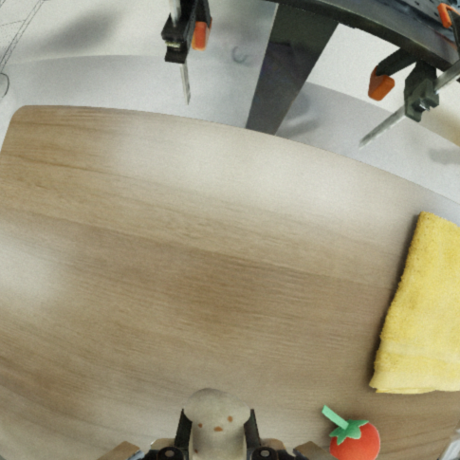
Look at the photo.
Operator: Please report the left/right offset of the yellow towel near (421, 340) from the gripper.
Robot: 7.4 inches to the right, more or less.
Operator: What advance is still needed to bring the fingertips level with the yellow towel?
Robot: Approximately 2.1 inches.
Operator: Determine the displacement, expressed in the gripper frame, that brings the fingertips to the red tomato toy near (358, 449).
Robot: That's 5.0 inches to the right, 3.1 inches down and 1.3 inches forward.
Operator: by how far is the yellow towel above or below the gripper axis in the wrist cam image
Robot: Approximately 0.6 inches up.
